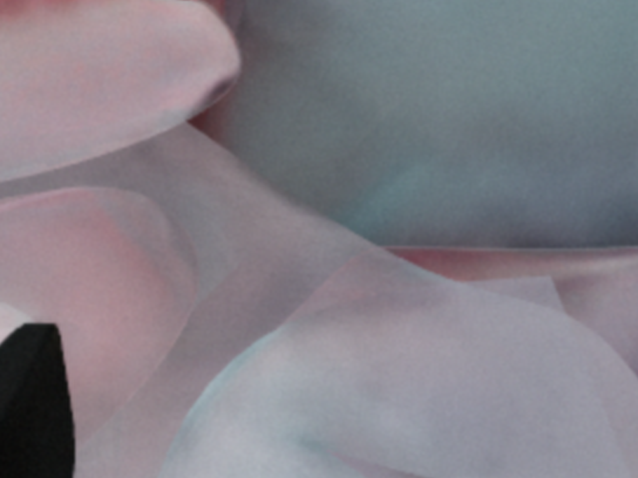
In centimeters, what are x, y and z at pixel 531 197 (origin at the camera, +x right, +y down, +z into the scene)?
(4.1, -0.8, 32.9)

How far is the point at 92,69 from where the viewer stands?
0.280m

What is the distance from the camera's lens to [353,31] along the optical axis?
32.5 centimetres

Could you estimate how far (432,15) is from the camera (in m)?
0.324

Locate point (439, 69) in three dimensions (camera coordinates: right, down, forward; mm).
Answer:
(23, -33, 326)

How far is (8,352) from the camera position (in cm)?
12.7

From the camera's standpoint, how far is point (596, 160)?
12.90 inches

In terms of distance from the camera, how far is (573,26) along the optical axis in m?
0.324

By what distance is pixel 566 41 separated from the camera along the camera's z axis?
324 mm

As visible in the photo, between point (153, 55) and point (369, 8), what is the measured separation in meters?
0.059

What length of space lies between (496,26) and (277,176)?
0.051 meters

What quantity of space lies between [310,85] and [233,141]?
0.019 meters

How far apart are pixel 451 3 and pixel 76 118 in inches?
3.23

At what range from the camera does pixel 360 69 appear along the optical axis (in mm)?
326

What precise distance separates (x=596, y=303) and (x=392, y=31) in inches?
2.64

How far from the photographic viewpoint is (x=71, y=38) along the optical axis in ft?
0.913

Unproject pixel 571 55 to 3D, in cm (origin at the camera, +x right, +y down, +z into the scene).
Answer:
(4.9, -3.6, 32.4)
